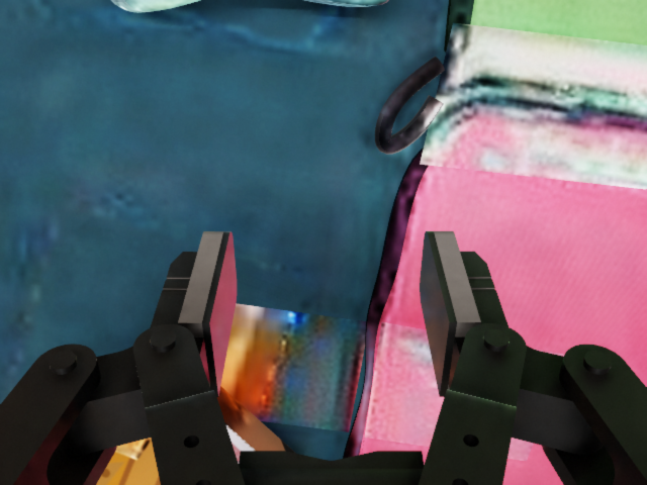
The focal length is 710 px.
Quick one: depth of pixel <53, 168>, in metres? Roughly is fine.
around 0.30 m
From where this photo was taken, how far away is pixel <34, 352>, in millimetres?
around 316 mm
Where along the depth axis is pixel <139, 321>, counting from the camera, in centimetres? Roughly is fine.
around 31 cm
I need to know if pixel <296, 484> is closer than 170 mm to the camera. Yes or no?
yes
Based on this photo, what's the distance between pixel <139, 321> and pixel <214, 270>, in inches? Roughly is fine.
around 6 in
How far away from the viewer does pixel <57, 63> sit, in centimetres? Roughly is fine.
around 29 cm
